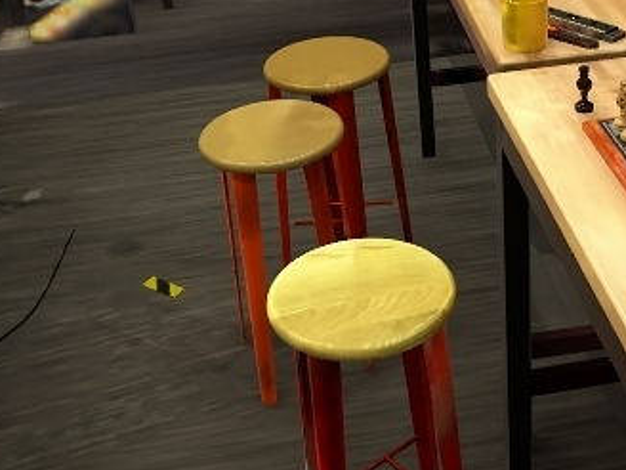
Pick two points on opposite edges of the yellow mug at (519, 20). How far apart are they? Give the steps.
Real size ≈ 8.3 cm
Edge pixels: (501, 20), (547, 20)
Size in pixels = 547 - 501 = 46 px
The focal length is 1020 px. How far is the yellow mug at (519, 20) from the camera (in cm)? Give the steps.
Distance from the camera = focal length * real size / size in pixels = 1020 * 8.3 / 46 = 184.0 cm
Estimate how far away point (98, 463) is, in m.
2.401
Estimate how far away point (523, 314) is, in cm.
202.7
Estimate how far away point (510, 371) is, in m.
2.093
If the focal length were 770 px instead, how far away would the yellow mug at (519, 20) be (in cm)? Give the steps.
Distance from the camera = focal length * real size / size in pixels = 770 * 8.3 / 46 = 138.9 cm
